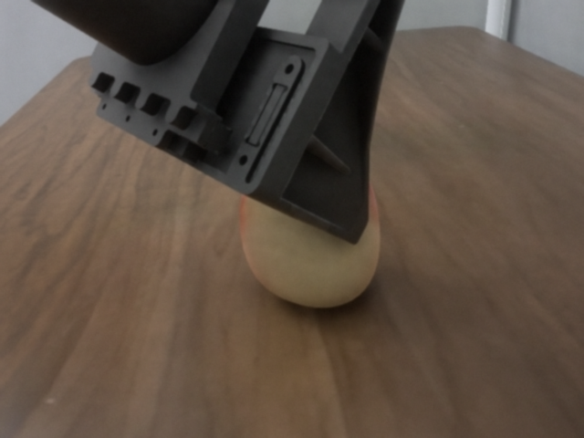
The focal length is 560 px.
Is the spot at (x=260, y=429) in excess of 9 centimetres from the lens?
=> Yep.
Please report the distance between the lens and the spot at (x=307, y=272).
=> 24.5 centimetres.
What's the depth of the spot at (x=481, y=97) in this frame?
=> 54.2 centimetres.
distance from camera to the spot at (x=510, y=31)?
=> 90.6 centimetres.
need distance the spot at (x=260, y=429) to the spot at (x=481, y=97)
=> 43.2 centimetres.
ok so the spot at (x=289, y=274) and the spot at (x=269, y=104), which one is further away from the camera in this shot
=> The spot at (x=289, y=274).
